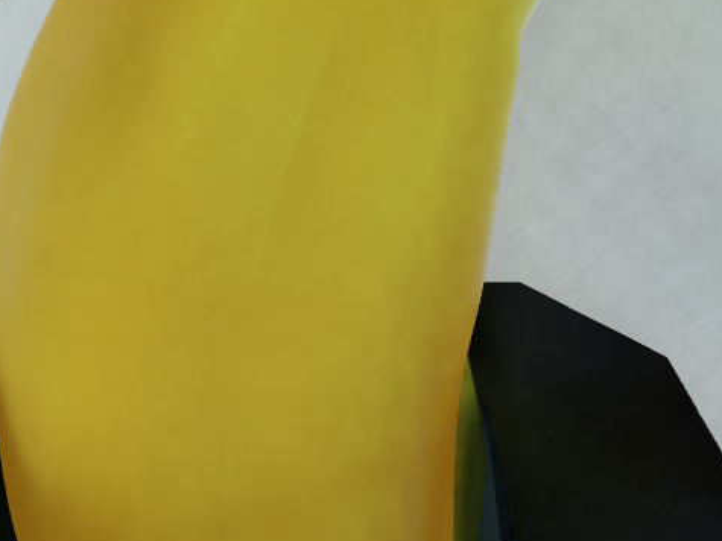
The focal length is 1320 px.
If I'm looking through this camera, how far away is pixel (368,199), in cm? 6.3 centimeters, roughly.
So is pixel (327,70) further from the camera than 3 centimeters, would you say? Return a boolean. true
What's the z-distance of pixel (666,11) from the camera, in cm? 9.4 centimeters.
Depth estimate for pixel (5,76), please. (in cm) About 10.6 centimeters from the camera.
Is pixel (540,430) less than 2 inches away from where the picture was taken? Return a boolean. false
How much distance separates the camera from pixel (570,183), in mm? Somewhere near 105 millimeters.
